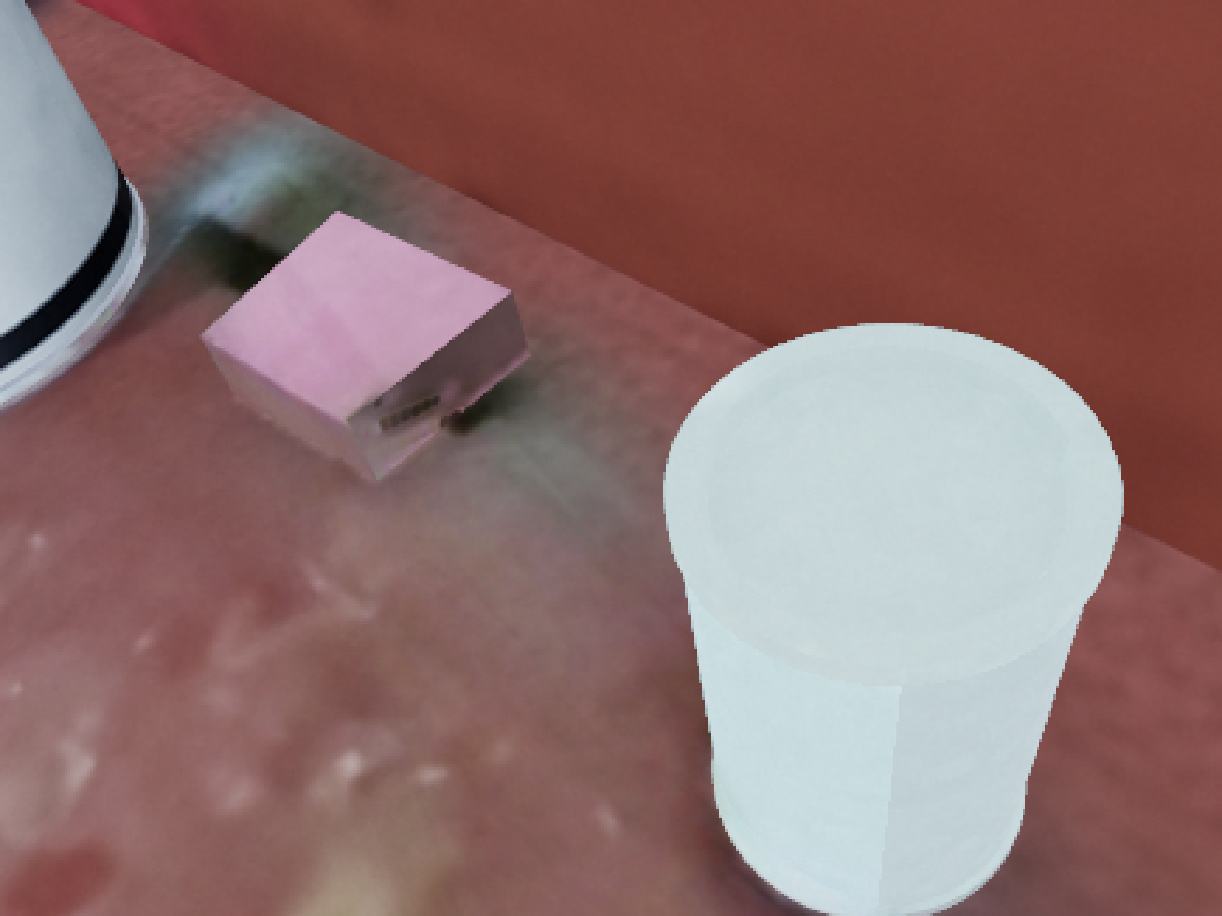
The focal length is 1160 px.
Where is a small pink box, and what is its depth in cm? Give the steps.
Pixel: (375, 341)
Opposite edges: (281, 421), (454, 264)
Size in pixels = √((454 - 281)² + (421 - 264)²) = 234 px
Real size ≈ 5.4 cm
Distance = focal length · real size / size in pixels = 1160 · 5.4 / 234 = 26.8 cm
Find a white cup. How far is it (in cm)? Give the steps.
Pixel: (936, 473)
Opposite edges: (671, 548), (1058, 677)
Size in pixels = √((1058 - 671)² + (677 - 548)²) = 408 px
Real size ≈ 4.6 cm
Distance = focal length · real size / size in pixels = 1160 · 4.6 / 408 = 13.1 cm
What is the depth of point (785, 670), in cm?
12.9
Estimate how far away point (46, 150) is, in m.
0.286
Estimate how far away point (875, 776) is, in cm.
14.2
